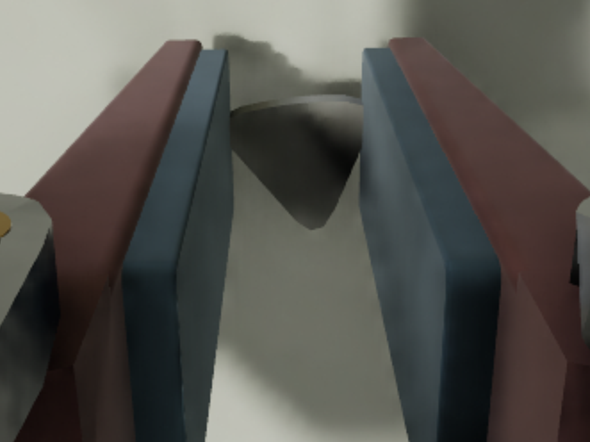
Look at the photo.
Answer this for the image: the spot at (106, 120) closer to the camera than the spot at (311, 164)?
yes
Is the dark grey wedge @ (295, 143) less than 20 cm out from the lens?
yes
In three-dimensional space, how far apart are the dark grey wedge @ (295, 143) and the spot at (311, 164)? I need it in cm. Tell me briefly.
Best guess: 0.3 cm.
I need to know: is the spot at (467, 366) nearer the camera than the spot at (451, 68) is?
yes
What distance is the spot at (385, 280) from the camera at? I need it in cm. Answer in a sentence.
It's about 8.3 cm away.
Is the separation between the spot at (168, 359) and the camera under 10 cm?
yes
